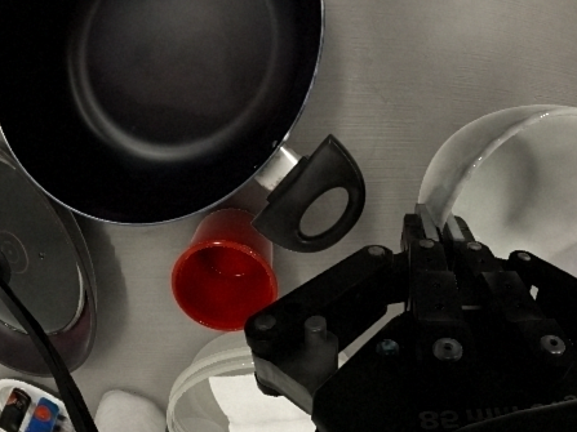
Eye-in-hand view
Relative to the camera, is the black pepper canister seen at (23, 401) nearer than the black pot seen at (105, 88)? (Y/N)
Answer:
N
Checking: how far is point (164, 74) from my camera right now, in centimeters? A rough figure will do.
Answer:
Maybe 30 cm.
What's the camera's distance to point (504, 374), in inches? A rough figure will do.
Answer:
Maybe 3 in.
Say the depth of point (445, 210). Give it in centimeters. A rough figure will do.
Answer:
The depth is 13 cm.
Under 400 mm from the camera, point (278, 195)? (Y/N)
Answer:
Y
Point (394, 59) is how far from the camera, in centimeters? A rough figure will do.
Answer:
It's roughly 30 cm from the lens.
